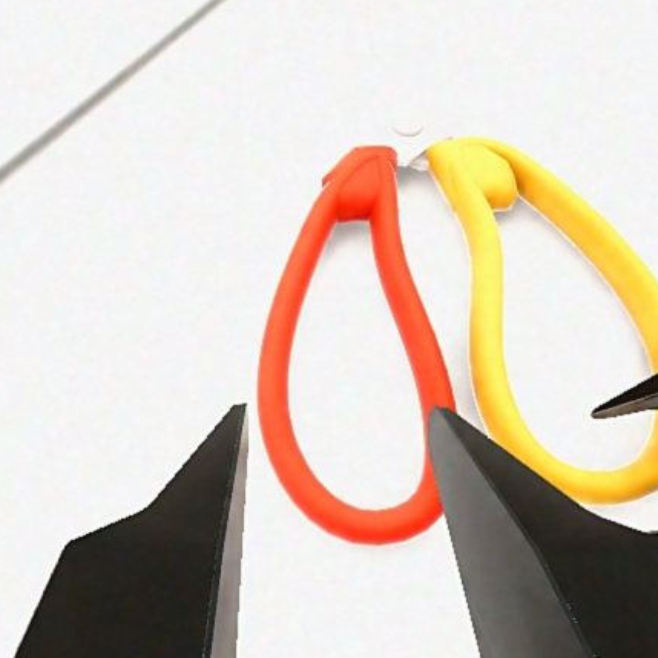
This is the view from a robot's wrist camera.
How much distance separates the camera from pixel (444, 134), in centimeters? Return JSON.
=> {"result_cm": 16.3}
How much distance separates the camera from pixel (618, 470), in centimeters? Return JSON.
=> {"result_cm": 12.5}
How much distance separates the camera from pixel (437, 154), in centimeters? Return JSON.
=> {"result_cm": 15.9}
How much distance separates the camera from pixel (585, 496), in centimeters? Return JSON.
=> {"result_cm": 12.2}
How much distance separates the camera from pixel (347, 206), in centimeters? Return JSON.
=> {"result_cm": 15.0}
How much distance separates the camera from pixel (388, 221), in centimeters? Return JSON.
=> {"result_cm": 14.6}
